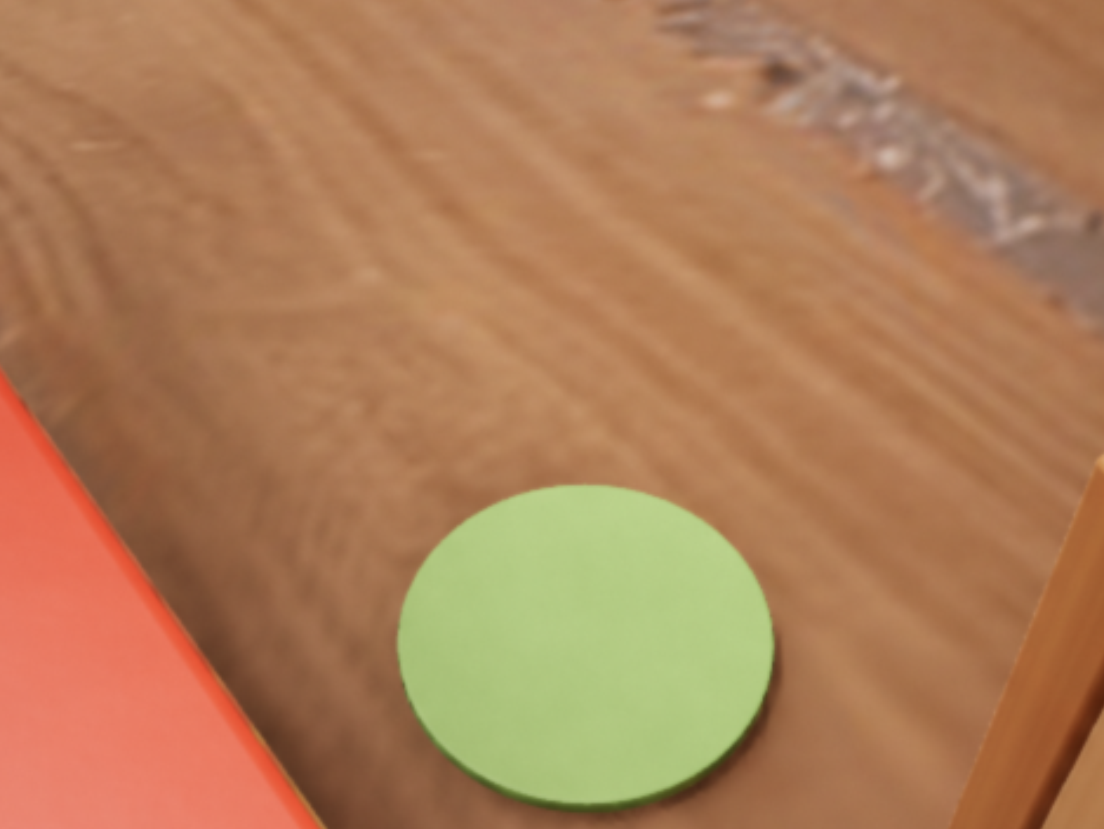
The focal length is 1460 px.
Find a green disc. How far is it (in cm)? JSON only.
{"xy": [547, 601], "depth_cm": 17.3}
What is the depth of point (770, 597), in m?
0.174
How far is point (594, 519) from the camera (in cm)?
18.0
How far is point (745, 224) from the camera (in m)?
0.215
